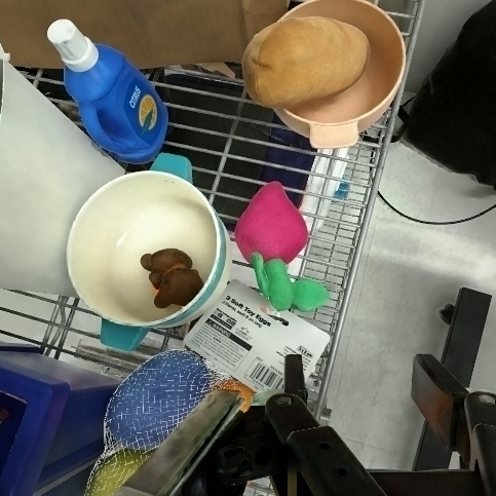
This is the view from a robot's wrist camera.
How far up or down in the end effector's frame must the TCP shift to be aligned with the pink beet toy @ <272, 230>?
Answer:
Up: 5.2 cm
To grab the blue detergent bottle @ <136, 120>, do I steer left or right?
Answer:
Left
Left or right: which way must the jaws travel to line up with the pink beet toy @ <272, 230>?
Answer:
Left
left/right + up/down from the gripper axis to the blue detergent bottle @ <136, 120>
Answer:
Left: 15.8 cm, then up: 14.2 cm
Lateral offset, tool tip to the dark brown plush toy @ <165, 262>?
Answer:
Left: 13.3 cm
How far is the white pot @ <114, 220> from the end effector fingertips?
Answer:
27.4 cm
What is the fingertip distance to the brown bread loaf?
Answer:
21.9 cm
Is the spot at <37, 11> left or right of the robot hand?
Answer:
Left
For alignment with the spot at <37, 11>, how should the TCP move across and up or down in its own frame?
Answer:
Left: 26.0 cm, then up: 24.5 cm
